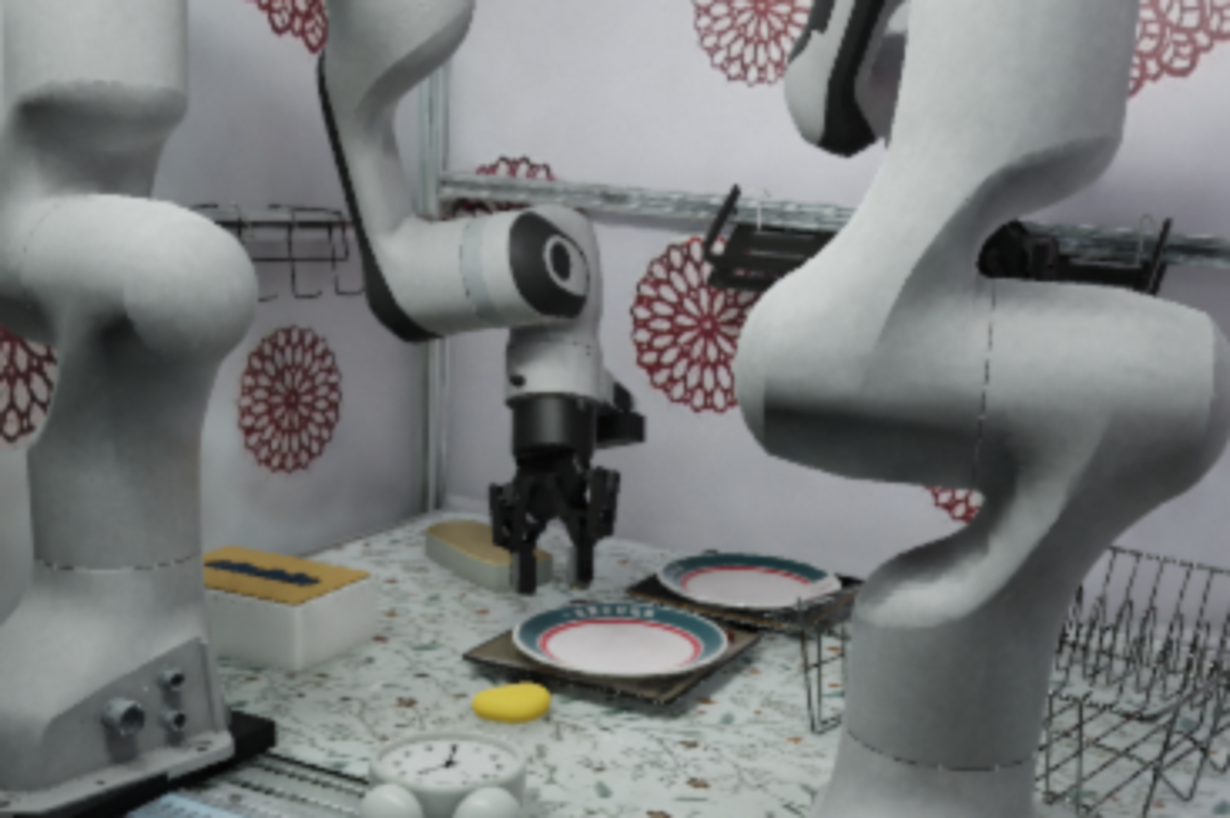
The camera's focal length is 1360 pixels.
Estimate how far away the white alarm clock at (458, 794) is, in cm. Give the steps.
Real size: about 10.4 cm
Edge pixels: (368, 794), (526, 794)
Size in pixels = 526 - 368 = 158 px
Depth = focal length * real size / size in pixels = 1360 * 10.4 / 158 = 89.5 cm
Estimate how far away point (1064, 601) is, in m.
0.70
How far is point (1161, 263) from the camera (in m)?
1.38
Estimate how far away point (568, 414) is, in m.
1.20
